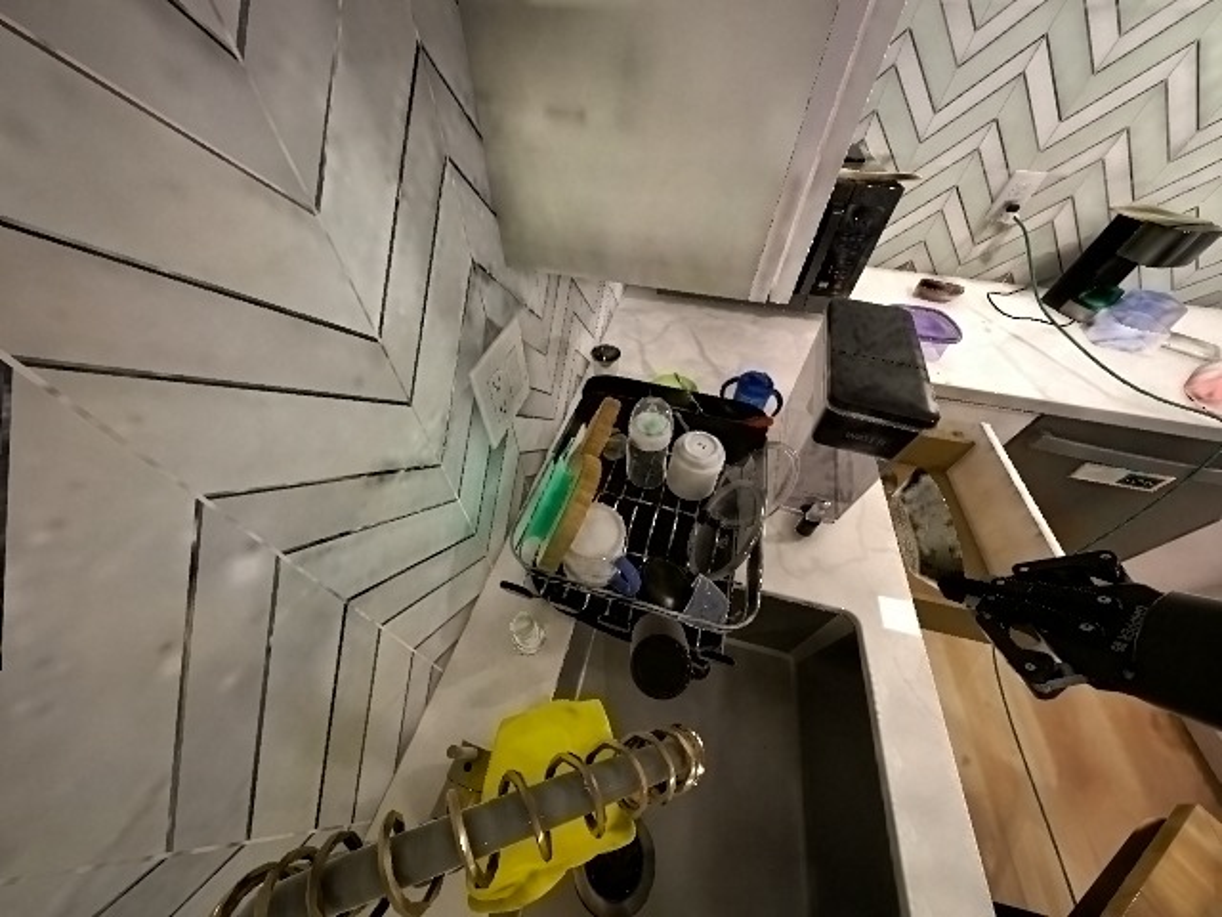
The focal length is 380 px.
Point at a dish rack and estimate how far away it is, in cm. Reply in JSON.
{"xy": [552, 587], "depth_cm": 57.6}
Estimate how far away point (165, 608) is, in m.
0.19
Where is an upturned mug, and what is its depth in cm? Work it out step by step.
Pixel: (686, 476)
Opposite edges: (683, 498), (706, 432)
Apparent size = √((706 − 683)² + (498 − 432)²) = 70 px
Physical size ≈ 11.0 cm
Depth = focal length × physical size / apparent size = 380 × 11.0 / 70 = 59.7 cm
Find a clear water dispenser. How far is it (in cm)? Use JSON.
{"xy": [860, 457], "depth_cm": 54.1}
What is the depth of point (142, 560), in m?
0.18
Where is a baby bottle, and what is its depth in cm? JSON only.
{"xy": [652, 461], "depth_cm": 57.5}
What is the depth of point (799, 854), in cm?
56.9
